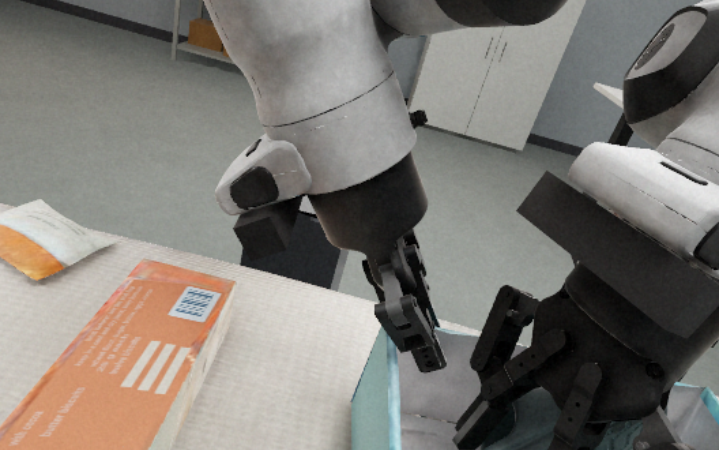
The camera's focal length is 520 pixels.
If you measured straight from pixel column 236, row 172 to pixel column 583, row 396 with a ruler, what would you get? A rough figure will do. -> 23 cm
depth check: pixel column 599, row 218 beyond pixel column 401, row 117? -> No
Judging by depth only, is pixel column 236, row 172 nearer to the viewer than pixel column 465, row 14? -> No
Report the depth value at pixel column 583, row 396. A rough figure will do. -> 27 cm
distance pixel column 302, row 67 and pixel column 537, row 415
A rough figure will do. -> 26 cm
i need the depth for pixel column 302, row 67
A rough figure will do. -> 28 cm
